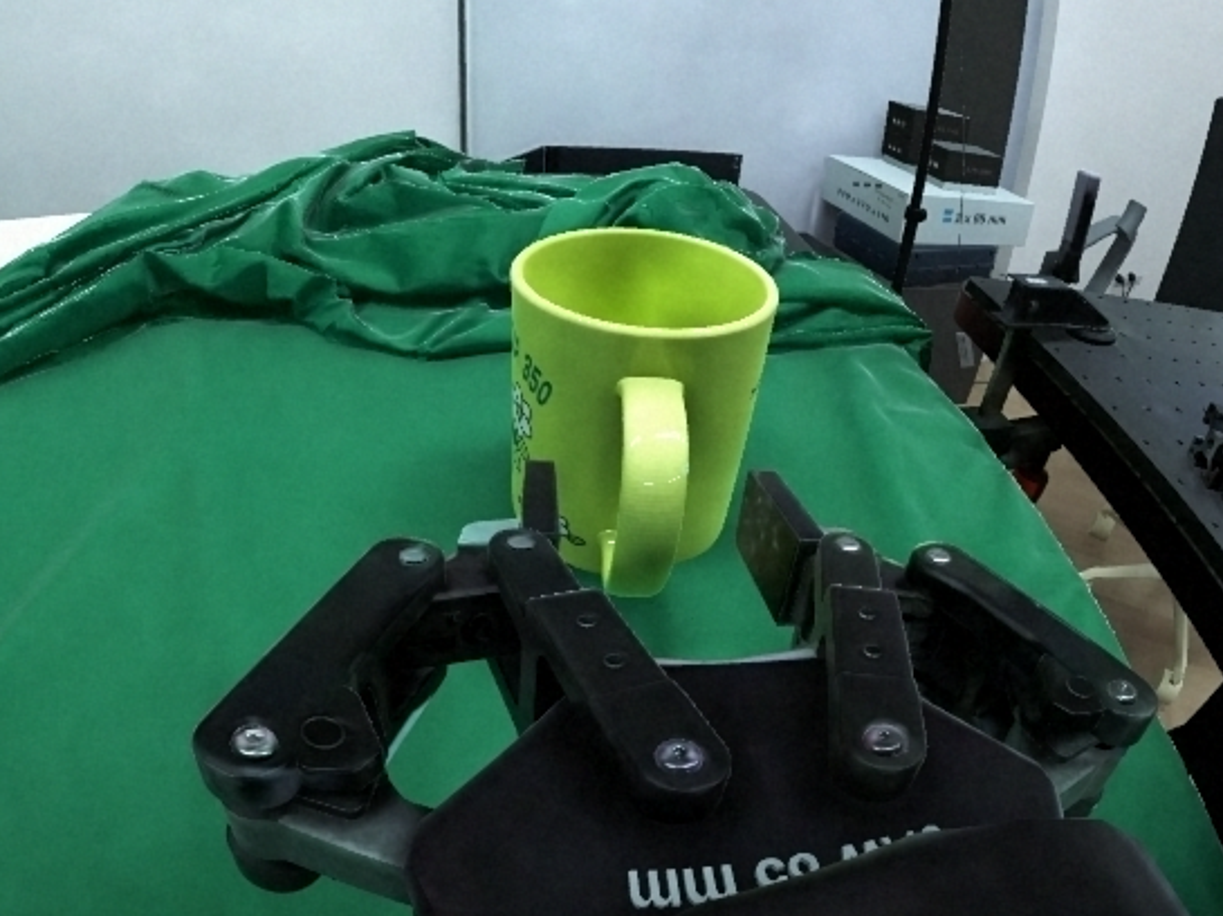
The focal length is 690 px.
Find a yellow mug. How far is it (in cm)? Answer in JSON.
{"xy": [604, 391], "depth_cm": 19.2}
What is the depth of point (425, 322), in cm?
38.5
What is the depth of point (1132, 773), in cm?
12.9
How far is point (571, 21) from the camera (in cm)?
131.1
